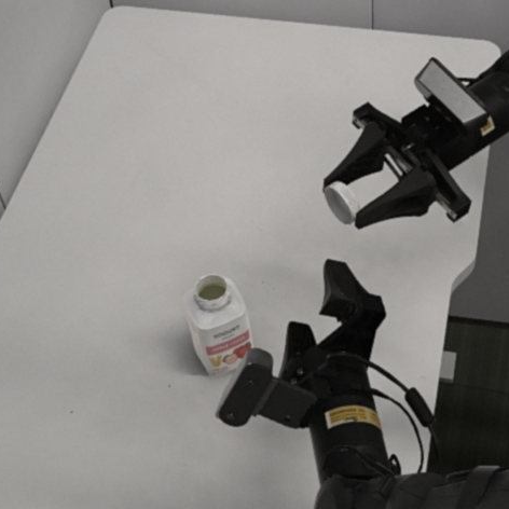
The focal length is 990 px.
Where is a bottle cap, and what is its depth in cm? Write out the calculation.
Pixel: (343, 206)
Opposite edges: (330, 184), (354, 220)
Apparent size = sqrt((354 - 330)^2 + (220 - 184)^2) = 43 px
Real size ≈ 3.9 cm
Distance from the camera = focal length * real size / apparent size = 990 * 3.9 / 43 = 89.8 cm
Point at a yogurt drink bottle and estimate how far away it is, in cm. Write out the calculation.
Pixel: (220, 349)
Opposite edges: (190, 330), (247, 316)
Apparent size = sqrt((247 - 190)^2 + (330 - 316)^2) = 59 px
Real size ≈ 6.4 cm
Distance from the camera = focal length * real size / apparent size = 990 * 6.4 / 59 = 107.4 cm
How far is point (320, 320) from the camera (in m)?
1.14
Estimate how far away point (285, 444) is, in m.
1.05
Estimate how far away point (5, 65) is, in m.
1.23
